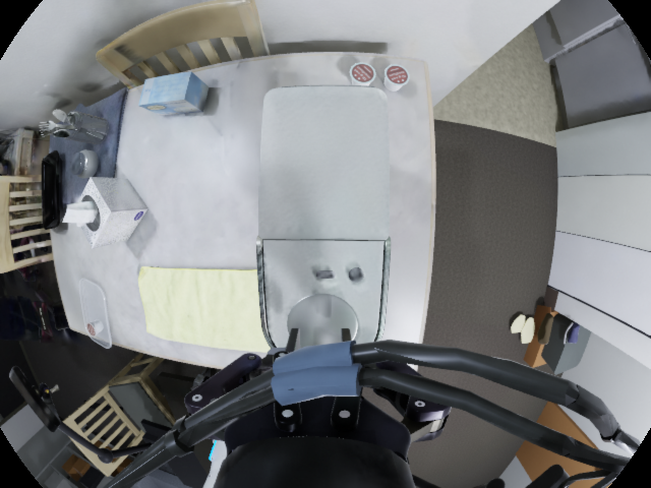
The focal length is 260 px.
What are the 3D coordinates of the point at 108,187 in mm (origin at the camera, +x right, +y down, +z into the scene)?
(-476, -124, 414)

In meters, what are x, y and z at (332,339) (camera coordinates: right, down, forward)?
(0.006, 0.085, 0.219)

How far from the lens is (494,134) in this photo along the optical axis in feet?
3.786

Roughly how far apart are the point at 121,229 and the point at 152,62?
530 millimetres

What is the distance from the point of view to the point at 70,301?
1.877 feet

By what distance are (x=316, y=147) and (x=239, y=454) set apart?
0.203m

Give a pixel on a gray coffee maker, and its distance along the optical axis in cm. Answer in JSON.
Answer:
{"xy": [314, 139], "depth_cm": 19.9}

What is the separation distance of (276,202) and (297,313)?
96 millimetres

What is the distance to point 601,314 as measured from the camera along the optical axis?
2.560ft

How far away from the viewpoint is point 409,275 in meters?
0.523

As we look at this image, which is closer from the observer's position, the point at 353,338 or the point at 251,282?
the point at 353,338

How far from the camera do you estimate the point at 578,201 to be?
1003 mm

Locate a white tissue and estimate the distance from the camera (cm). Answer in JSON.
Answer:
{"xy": [84, 214], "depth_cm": 36.3}

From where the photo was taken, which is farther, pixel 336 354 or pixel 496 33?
pixel 496 33

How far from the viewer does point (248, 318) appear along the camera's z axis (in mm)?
542

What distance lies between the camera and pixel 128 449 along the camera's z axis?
1.644ft

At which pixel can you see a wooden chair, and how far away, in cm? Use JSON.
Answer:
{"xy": [38, 231], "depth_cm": 66.2}

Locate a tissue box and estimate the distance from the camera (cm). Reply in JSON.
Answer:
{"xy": [109, 228], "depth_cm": 41.5}

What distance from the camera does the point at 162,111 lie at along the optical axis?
0.445 meters

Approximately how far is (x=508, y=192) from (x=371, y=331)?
1463mm

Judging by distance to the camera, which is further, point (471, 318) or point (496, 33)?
point (471, 318)
